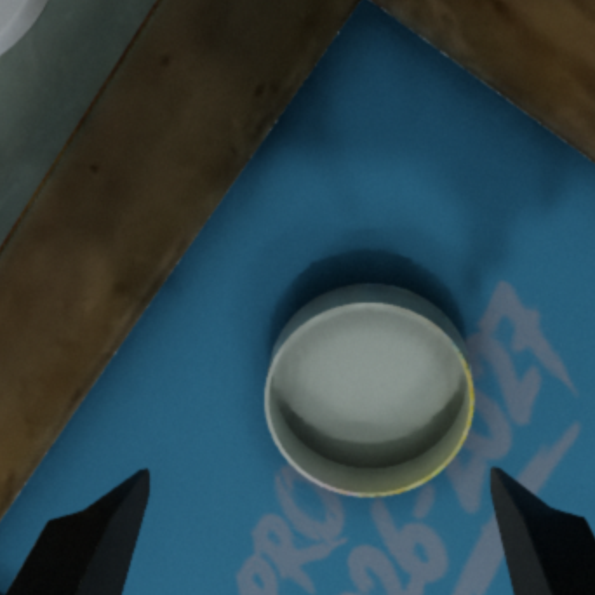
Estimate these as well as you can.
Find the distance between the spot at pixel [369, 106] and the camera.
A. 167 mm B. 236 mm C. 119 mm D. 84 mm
B
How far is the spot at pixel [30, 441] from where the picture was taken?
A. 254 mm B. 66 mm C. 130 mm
A
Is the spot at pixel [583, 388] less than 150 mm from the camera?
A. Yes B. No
B
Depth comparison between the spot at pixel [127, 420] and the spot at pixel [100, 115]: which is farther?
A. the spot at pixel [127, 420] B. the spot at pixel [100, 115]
A
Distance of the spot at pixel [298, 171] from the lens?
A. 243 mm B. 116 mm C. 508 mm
A
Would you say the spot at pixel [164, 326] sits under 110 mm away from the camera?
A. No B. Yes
A
